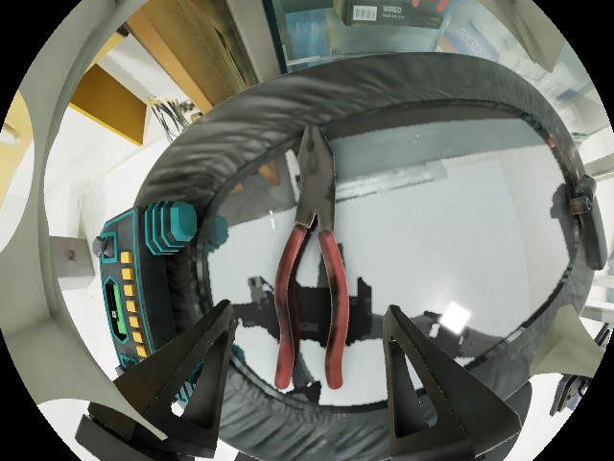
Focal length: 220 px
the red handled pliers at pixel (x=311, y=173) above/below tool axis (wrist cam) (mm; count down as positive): -40
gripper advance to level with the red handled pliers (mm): 84
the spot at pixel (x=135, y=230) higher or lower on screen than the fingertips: higher
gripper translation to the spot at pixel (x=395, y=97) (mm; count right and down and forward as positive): +73, -100, +140
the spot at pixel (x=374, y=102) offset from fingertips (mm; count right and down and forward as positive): +52, -93, +136
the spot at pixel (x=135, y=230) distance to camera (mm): 126
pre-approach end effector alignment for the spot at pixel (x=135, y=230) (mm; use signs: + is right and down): -125, -18
